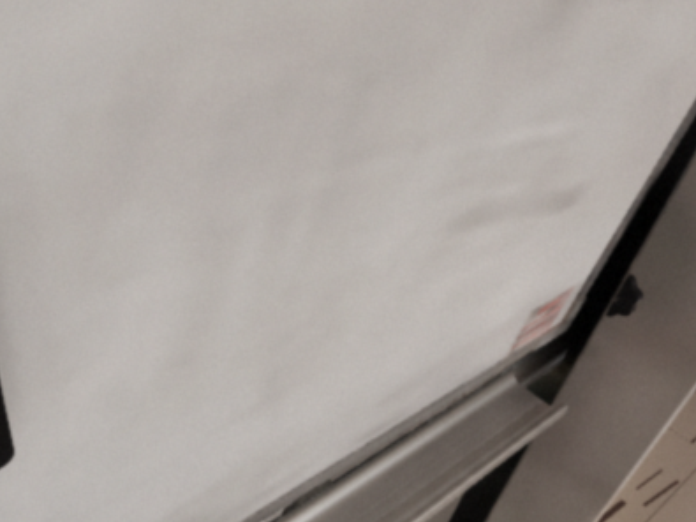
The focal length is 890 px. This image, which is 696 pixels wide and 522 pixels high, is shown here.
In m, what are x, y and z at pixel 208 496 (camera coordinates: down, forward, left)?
(0.162, 0.611, 0.097)

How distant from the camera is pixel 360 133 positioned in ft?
1.553

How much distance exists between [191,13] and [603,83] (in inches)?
17.67

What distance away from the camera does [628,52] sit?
700 millimetres

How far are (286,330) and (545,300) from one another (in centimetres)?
47.2

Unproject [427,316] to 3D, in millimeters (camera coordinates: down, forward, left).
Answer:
(43, 722, -59)

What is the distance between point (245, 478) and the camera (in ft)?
2.108

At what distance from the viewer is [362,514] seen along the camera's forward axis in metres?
0.791

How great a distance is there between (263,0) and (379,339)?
0.364 metres

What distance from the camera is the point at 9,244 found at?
32.2cm

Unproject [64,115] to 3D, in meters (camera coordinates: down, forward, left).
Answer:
(-0.052, 0.306, 0.101)

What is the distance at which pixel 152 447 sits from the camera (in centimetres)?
50.6

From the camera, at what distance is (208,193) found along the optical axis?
0.401 metres

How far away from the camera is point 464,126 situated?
0.564 metres

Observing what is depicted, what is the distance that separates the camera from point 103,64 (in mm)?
306

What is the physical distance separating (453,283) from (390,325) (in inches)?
2.96
